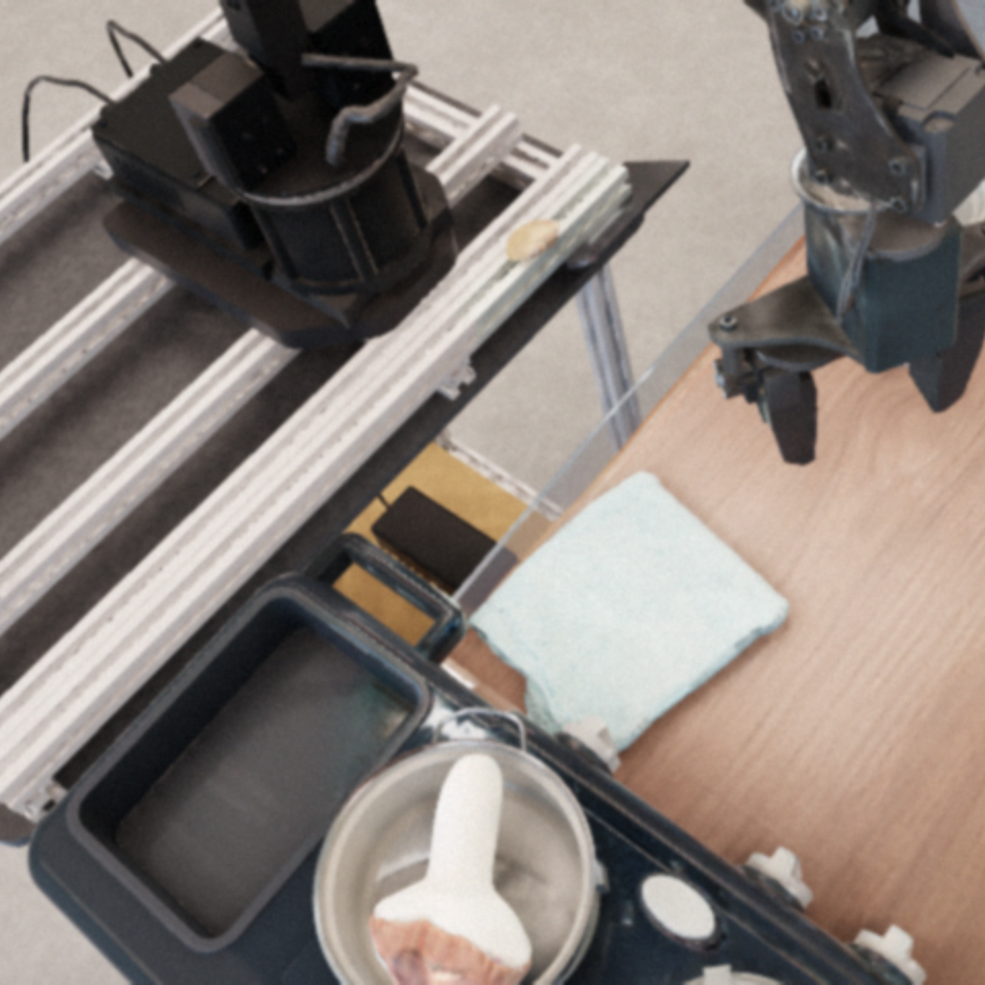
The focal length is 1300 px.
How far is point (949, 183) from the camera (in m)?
0.34
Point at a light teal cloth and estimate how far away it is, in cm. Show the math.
Location: (610, 641)
Endpoints: (525, 691), (719, 537)
Span in the image = √((719 − 525)² + (691 − 537)²) = 248 px
Real span ≈ 11.2 cm
Depth = focal length × real span / span in the image = 1300 × 11.2 / 248 = 58.7 cm
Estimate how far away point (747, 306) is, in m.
0.41
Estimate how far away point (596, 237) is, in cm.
73.5
